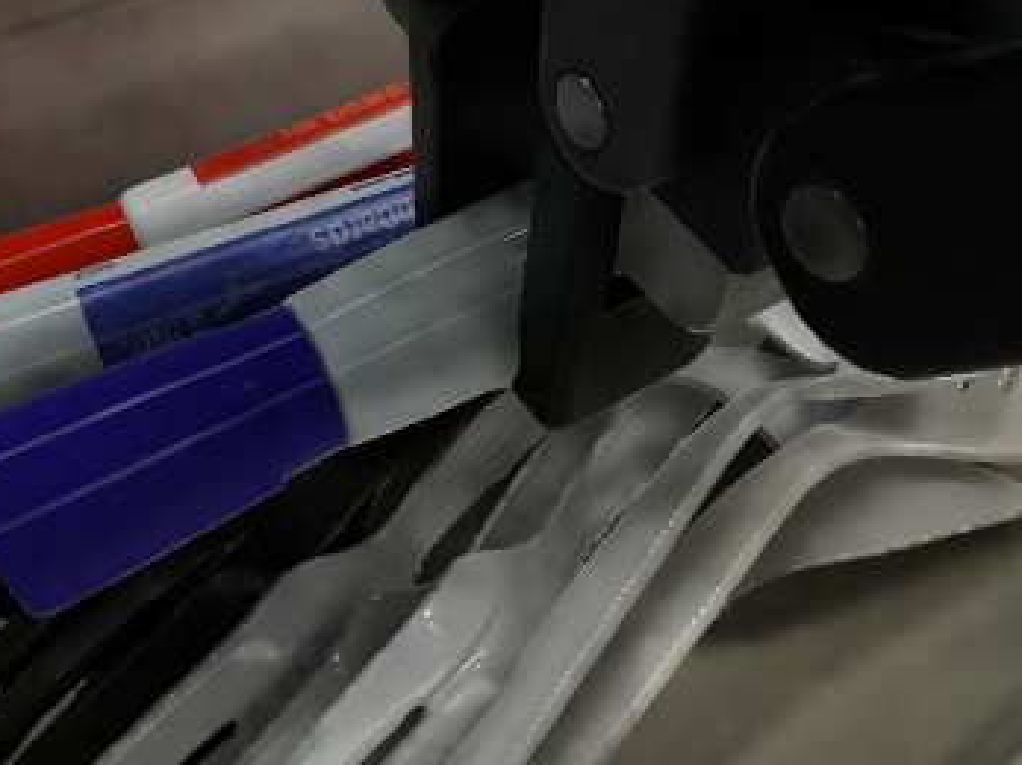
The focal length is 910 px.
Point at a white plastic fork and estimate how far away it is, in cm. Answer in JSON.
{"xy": [478, 601], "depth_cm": 9.4}
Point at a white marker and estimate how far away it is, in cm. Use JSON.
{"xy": [419, 351], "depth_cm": 8.4}
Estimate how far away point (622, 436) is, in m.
0.130
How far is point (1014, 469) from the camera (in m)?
0.131
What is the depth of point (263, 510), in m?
0.104
